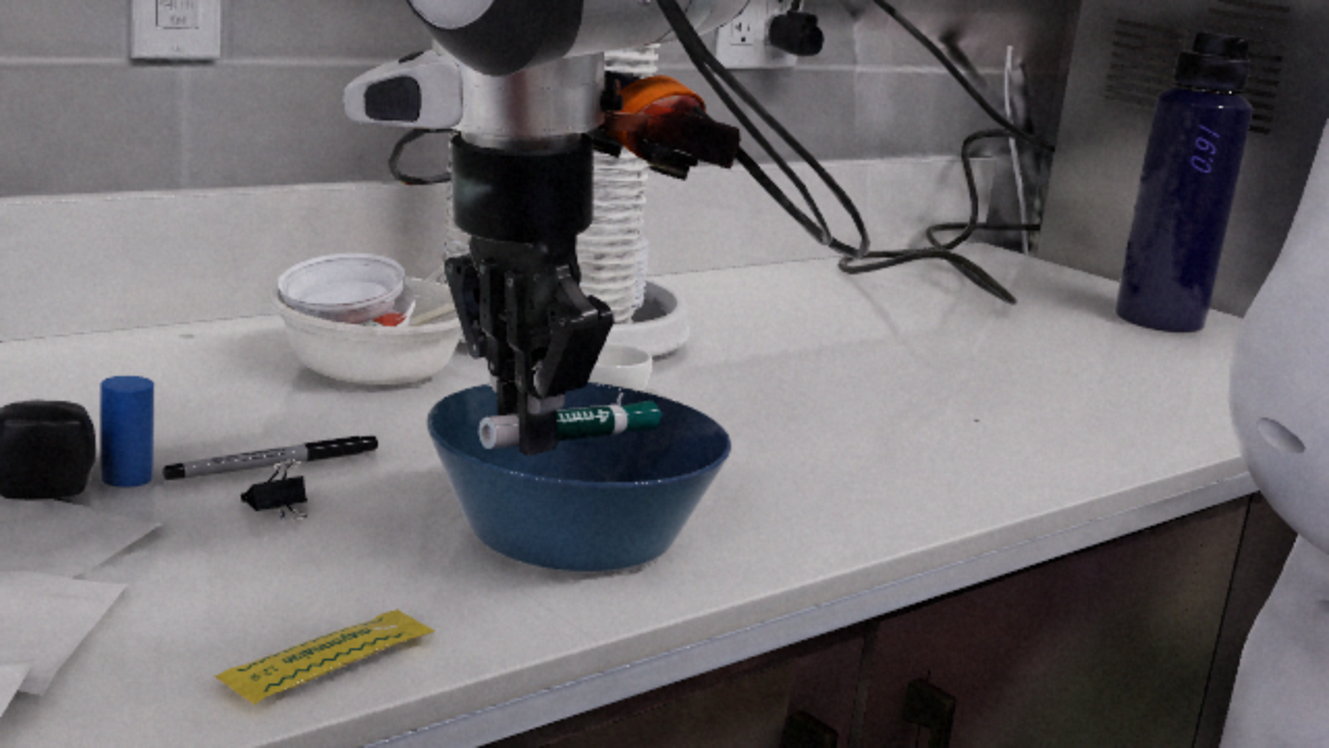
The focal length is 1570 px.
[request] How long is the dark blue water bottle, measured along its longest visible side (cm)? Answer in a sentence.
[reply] From one end to the other, the dark blue water bottle is roughly 29.0 centimetres.
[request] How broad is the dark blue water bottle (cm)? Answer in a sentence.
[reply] For the dark blue water bottle, the width is 8.9 centimetres.
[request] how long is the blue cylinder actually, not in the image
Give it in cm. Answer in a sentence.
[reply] The estimate for the length of the blue cylinder is 6.5 centimetres.
